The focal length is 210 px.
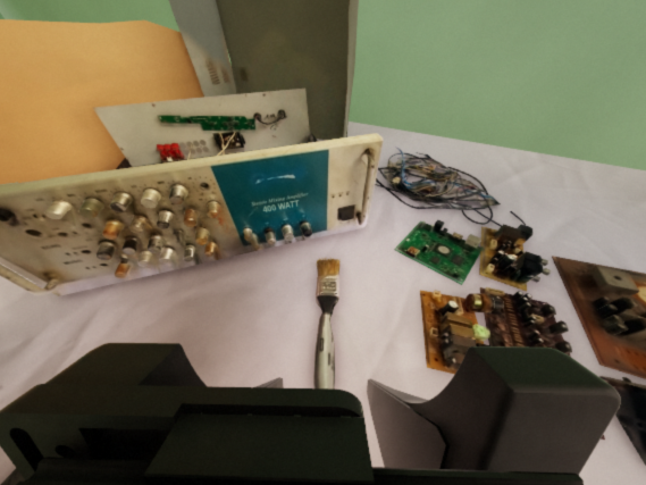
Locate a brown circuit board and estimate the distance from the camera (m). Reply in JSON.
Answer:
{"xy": [604, 307], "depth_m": 0.247}

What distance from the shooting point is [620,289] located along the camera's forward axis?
0.254m

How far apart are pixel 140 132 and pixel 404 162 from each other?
60.3 centimetres

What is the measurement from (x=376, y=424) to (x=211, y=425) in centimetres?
12.0

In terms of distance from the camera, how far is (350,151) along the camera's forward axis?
261 millimetres

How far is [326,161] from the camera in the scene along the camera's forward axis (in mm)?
260

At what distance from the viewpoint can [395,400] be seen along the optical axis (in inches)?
3.33

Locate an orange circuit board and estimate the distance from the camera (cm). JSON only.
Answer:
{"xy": [460, 328], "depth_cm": 21.7}

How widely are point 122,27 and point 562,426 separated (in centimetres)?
77.5

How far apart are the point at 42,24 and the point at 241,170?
502 mm

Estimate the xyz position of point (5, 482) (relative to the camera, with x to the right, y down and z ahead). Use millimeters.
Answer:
(-241, 182, 145)

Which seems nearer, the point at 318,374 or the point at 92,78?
the point at 318,374

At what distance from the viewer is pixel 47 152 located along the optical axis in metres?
0.411

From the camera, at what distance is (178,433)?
29mm

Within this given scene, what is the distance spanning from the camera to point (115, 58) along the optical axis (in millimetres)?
453

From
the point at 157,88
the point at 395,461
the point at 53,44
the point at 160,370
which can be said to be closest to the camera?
the point at 160,370

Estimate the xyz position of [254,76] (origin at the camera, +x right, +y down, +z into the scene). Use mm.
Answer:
(-201, -480, 639)

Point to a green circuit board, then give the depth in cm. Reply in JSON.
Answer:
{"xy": [447, 260], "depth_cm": 31.2}

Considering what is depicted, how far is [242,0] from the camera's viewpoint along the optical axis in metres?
0.541

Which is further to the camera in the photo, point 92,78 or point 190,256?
point 92,78

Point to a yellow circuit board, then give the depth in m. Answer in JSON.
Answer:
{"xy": [526, 268], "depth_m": 0.270}

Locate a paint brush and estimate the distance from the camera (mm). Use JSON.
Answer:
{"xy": [329, 282], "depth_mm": 275}
